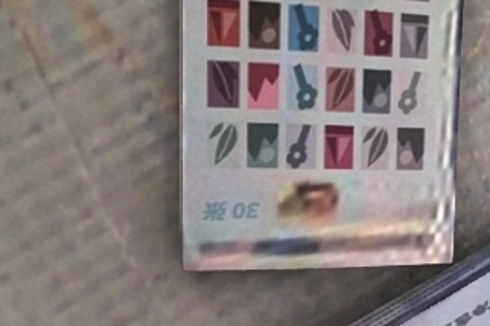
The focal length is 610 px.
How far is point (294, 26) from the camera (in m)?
0.203
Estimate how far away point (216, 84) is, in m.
0.200
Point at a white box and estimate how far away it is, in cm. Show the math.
Pixel: (270, 84)
Edges: (179, 69), (460, 69)
Apparent span = 460 - 179 = 281 px
True span ~ 9.8 cm
Distance = focal length * true span / apparent span = 610 * 9.8 / 281 = 21.3 cm
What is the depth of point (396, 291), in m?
0.241
